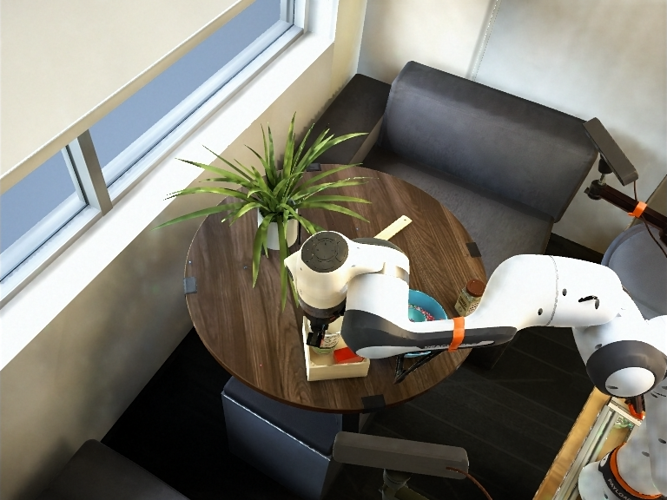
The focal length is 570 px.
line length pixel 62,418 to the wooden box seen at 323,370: 3.4 ft
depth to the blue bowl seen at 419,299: 4.4 ft
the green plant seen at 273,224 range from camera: 4.5 ft
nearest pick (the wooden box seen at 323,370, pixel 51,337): the wooden box seen at 323,370
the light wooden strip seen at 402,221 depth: 5.2 ft
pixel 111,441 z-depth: 7.0 ft
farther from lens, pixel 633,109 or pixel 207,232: pixel 633,109
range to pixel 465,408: 7.8 ft
